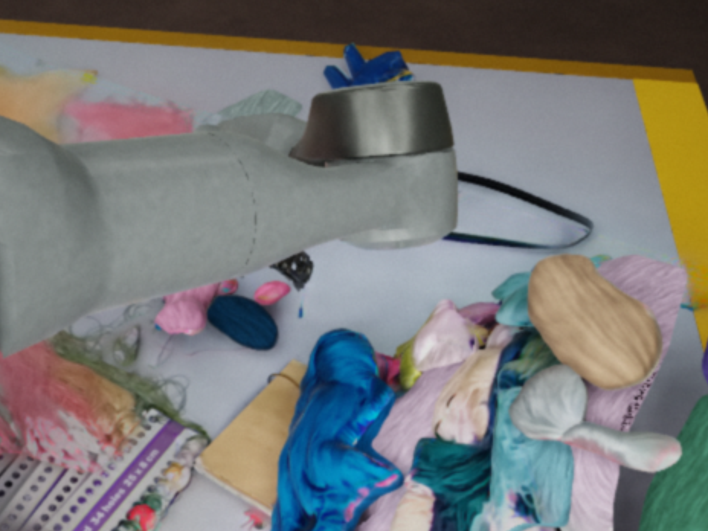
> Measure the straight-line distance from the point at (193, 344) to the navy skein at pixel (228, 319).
They're about 58 millimeters apart.
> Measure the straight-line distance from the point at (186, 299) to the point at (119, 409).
They're about 190 millimeters apart.
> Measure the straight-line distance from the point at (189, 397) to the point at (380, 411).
They're about 282 millimeters apart.
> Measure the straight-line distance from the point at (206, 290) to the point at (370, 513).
They're about 441 millimeters apart.
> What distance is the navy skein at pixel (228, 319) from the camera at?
It's roughly 1228 millimeters from the lens.
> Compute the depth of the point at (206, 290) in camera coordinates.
Estimated at 1264 millimeters.
